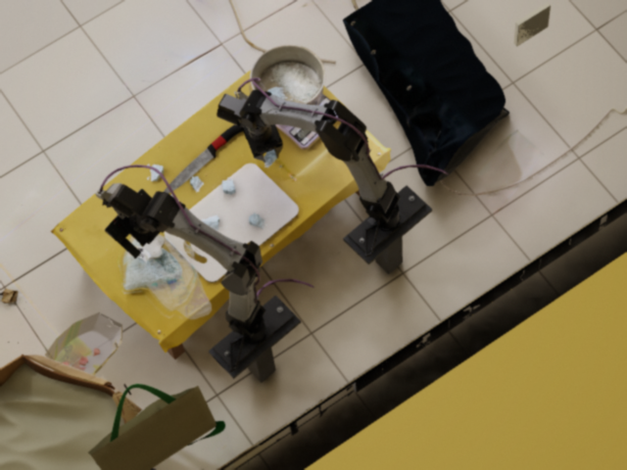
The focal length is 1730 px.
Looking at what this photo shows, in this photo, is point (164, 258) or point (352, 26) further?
point (352, 26)

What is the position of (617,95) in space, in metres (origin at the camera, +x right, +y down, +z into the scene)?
(0.861, -0.395, 4.889)

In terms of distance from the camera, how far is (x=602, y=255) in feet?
15.34

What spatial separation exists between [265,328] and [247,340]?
0.178 feet

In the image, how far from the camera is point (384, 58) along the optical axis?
4870 millimetres

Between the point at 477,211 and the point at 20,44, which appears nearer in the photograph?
the point at 477,211

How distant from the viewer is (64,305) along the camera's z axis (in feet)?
15.41

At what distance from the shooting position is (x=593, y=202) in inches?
186.90

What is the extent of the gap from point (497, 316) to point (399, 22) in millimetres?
915

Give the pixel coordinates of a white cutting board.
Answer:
(233,210)

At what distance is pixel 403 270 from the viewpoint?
184.56 inches

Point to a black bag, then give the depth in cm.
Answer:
(446,105), 476.7 cm

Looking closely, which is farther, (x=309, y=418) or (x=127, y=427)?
(x=309, y=418)

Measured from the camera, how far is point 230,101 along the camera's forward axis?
4304 mm

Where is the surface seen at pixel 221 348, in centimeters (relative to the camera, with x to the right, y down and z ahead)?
(-23.0, 28.4, 434.0)

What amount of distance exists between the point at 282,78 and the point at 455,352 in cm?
86.3

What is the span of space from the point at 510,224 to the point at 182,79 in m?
1.04

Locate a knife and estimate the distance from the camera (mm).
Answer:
[194, 164], 4589 mm

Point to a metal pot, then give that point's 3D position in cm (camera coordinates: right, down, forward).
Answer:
(291,53), at (-5.9, -48.8, 464.3)

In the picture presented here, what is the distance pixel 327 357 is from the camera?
4589mm

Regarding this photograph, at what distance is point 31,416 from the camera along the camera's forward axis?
4.27 m
